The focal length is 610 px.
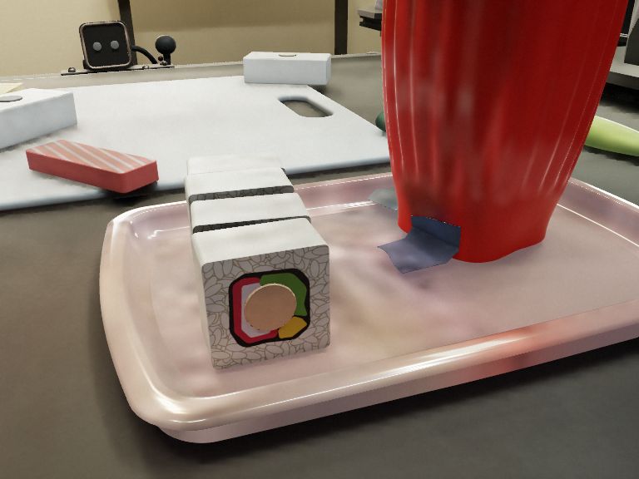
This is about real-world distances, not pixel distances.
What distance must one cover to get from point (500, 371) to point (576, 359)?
0.029m

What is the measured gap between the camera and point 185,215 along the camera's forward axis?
274mm

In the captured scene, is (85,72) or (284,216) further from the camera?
(85,72)

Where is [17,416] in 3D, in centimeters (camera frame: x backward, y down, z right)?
(-17.2, 5.0, -8.5)

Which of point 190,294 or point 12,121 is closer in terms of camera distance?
point 190,294

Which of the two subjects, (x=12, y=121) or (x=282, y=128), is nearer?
(x=12, y=121)

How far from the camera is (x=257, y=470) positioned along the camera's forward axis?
15.4 centimetres

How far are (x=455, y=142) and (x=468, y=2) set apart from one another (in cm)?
4.7

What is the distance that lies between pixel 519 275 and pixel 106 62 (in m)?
0.535

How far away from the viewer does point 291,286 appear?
17.8 centimetres

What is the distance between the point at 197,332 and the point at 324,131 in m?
0.233

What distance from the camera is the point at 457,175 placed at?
0.728ft

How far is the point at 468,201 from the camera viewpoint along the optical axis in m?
0.225

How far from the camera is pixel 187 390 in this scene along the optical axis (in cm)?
17.6

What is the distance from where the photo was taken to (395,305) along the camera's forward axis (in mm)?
217

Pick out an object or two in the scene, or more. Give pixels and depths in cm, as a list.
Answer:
- white rectangular block (16, 116): 37.4 cm
- red cup (512, 151): 21.2 cm
- salmon (108, 165): 30.9 cm

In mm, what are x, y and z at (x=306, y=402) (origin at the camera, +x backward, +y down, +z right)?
(-156, 42, -3)

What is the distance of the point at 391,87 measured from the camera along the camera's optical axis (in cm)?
23.1
